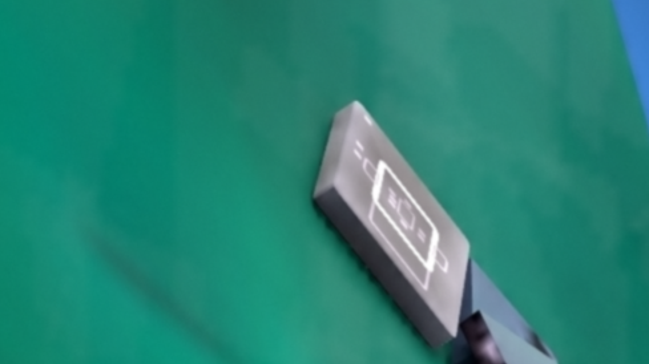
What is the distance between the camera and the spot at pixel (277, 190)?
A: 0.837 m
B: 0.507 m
B

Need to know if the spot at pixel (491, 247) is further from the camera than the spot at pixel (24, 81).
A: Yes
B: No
A

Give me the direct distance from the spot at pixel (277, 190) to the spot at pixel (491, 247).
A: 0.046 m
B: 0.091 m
B

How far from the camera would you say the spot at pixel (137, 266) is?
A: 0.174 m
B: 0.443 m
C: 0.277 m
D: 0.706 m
B

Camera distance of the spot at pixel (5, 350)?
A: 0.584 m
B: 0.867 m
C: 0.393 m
C

